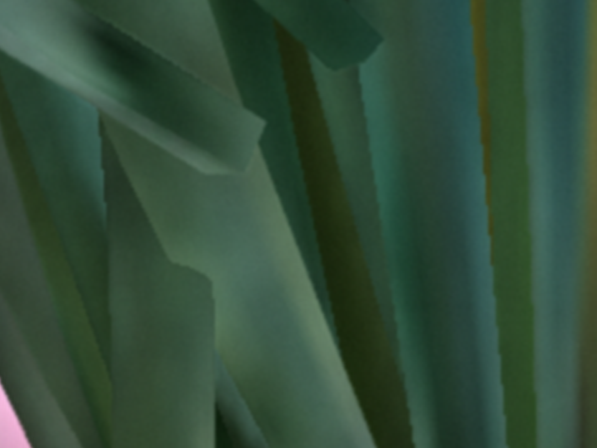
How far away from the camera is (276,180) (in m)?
0.066

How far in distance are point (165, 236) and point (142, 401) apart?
11 millimetres

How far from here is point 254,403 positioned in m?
0.070

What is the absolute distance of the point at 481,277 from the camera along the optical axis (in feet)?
0.227

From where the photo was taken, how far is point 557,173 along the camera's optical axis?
0.064 meters

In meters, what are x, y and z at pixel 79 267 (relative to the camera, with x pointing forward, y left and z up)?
(0.072, 0.013, -0.003)

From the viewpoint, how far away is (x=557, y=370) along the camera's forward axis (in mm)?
73

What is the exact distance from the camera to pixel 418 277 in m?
0.068

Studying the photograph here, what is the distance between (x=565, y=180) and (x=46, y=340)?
2.9 cm

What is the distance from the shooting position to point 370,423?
0.081 meters

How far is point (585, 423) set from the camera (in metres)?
0.076

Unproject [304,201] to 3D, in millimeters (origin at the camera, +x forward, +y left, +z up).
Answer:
(66, 0, 1)

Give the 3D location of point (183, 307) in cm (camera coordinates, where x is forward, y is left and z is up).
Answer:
(6.3, 0.6, -0.4)

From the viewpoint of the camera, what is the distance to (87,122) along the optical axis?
65 millimetres
